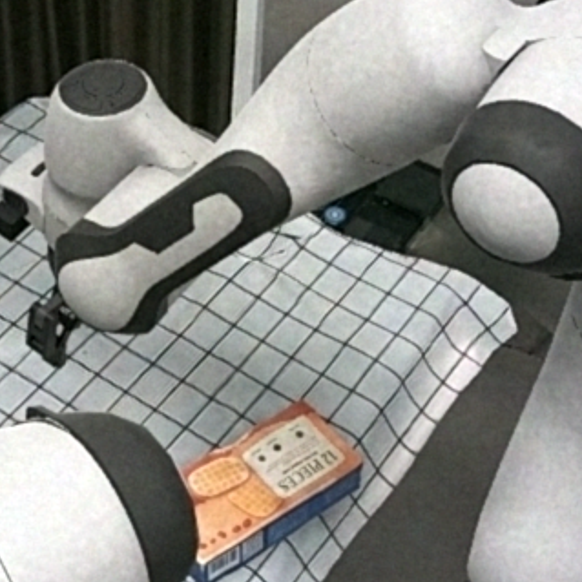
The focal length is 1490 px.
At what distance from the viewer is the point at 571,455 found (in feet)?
3.282

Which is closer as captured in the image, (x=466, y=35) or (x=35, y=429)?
(x=35, y=429)

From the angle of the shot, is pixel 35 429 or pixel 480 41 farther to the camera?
pixel 480 41

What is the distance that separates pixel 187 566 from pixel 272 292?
37.40 inches

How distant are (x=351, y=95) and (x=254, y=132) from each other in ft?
0.280

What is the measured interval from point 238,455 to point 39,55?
82.3 centimetres

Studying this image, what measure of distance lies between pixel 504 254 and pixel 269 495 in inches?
25.14

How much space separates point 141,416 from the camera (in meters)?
1.539

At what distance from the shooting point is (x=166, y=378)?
1.574 m

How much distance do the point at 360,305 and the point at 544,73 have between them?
0.825 metres

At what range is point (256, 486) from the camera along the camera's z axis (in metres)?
1.444

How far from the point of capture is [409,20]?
2.910 feet

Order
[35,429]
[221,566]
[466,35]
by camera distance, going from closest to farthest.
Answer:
[35,429] → [466,35] → [221,566]

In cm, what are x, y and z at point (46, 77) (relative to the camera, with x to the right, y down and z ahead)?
(-34.4, -30.1, 208.9)

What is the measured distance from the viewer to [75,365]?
1575 millimetres

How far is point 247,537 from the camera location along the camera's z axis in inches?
55.34

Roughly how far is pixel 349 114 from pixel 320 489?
0.595 metres

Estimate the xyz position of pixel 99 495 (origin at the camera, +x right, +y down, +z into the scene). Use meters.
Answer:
(-0.088, 0.094, 0.684)

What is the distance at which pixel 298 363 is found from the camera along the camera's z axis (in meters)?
1.595

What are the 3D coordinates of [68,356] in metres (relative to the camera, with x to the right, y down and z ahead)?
(-0.237, 0.070, 1.582)

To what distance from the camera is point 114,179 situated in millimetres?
1178

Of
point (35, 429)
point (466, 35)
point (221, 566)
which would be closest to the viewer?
point (35, 429)

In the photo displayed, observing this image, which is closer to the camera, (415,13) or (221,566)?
(415,13)
